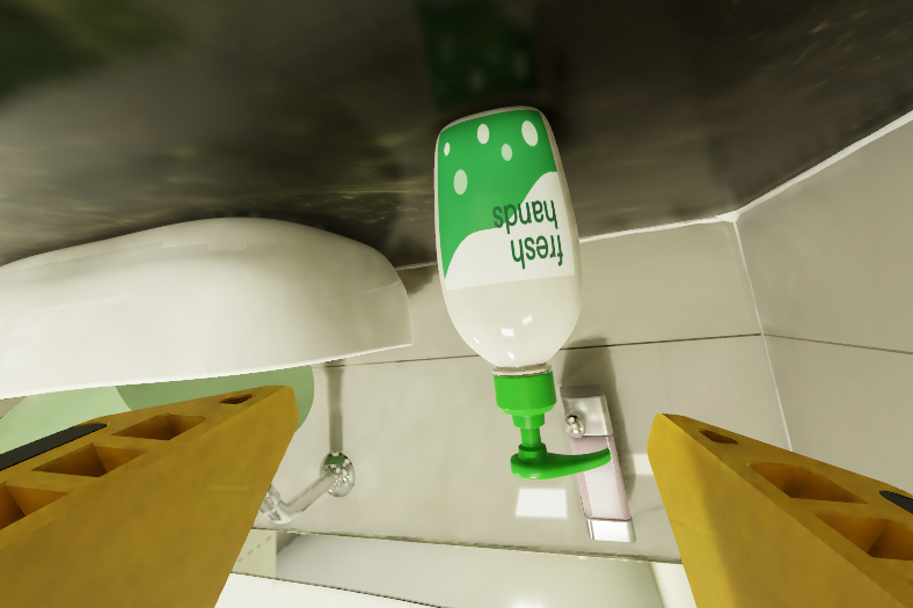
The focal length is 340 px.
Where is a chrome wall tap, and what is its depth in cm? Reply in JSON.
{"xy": [335, 476], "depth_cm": 56.8}
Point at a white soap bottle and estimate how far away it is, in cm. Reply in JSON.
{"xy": [508, 300], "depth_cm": 15.3}
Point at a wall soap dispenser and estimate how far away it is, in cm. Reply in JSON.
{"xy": [582, 400], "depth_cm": 43.5}
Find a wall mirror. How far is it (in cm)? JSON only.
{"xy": [460, 573], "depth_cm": 50.5}
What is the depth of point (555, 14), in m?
0.122
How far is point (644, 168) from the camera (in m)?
0.273
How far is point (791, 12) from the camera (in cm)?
13.2
